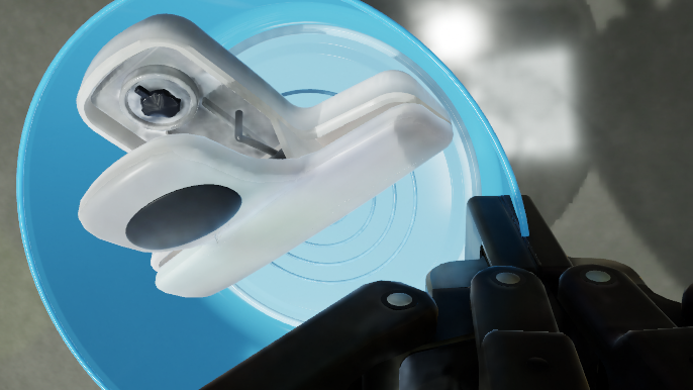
> distance camera the white clip at x=300, y=170
Give it in centimeters. No need to be exact. Answer in a sentence.
From where the picture was taken, the white clip at x=300, y=170 is about 17 cm away.
> In this picture, how far from the camera is the spot at pixel x=260, y=211? Give it in centimeters. No need to be exact. Answer in a sentence.
In camera coordinates, the spot at pixel x=260, y=211 has a depth of 17 cm.
> what is distance between the white clip at x=300, y=170 and the spot at pixel x=67, y=11
Give it in centimeters. No need to be exact. Answer in a sentence.
In the real scene, the white clip at x=300, y=170 and the spot at pixel x=67, y=11 are separated by 14 cm, point to point.
> Hey, which is nearer the camera, the spot at pixel x=571, y=36 or the spot at pixel x=370, y=98? Answer in a sentence.
Comparing the spot at pixel x=571, y=36 and the spot at pixel x=370, y=98, the smaller distance from the camera belongs to the spot at pixel x=370, y=98.
> From where this photo was taken, how far away is the spot at pixel x=238, y=148? Give it in centimeters. No need to be exact. Answer in a sentence.
The picture puts the spot at pixel x=238, y=148 at a depth of 18 cm.
> In the actual world, the spot at pixel x=260, y=211 is how far from the spot at pixel x=571, y=36? Give it in centimeters. No need to be exact. Reply in plain English.
Straight-line distance, the spot at pixel x=260, y=211 to the spot at pixel x=571, y=36: 10 cm.
> depth from camera for the spot at pixel x=513, y=118
Give it in centimeters. No need to be exact. Answer in a sentence.
The range from the camera to the spot at pixel x=513, y=118 is 23 cm.
